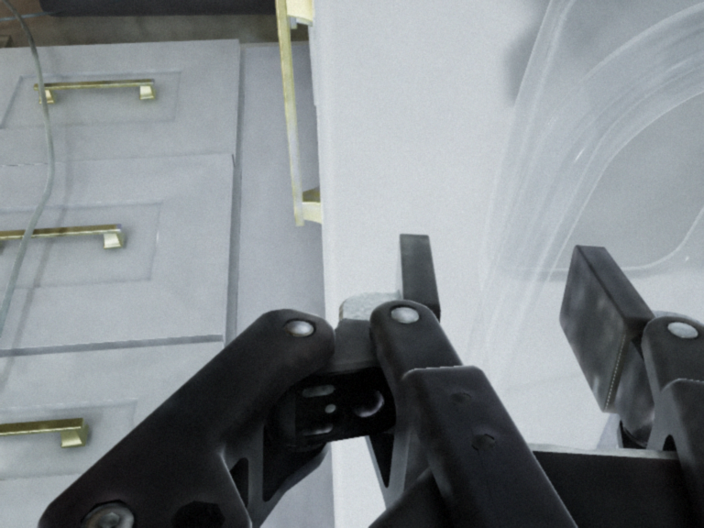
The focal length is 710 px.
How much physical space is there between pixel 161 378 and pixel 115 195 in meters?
0.264

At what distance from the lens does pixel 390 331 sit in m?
0.119

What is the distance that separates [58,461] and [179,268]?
0.224m

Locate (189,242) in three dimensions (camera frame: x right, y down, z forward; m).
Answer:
(-0.174, -0.023, 0.761)

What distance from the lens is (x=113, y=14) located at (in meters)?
1.138

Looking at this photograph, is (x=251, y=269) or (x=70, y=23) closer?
(x=251, y=269)

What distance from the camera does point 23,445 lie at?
1.990ft

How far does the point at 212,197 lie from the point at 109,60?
13.48 inches

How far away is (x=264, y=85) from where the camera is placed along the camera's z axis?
39.12 inches

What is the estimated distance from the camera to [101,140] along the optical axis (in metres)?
0.884

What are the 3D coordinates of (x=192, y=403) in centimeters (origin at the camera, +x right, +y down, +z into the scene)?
(-2.2, 1.9, 9.9)

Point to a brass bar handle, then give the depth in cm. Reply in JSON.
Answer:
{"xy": [311, 202], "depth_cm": 41.3}

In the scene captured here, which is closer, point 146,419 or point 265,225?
point 146,419

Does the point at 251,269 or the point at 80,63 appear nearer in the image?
the point at 251,269

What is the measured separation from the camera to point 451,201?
22.4cm

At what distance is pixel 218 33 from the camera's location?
1.184 meters

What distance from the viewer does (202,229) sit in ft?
2.539

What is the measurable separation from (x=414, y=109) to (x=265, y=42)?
3.518 feet
